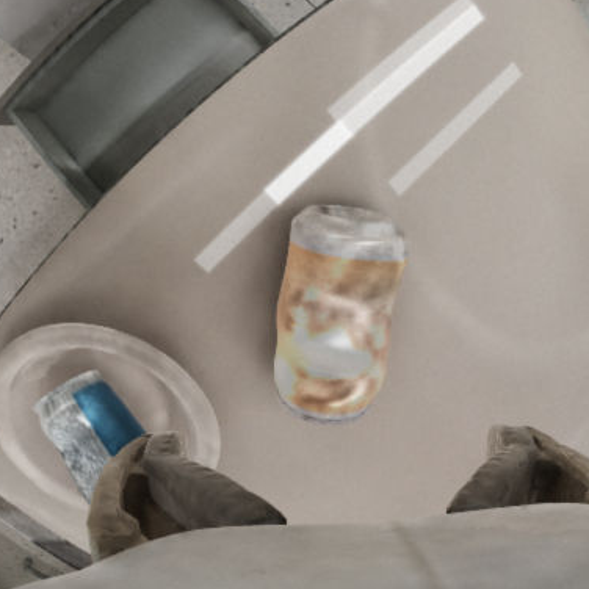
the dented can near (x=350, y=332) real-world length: 0.119 metres
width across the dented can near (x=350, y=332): 0.059 metres
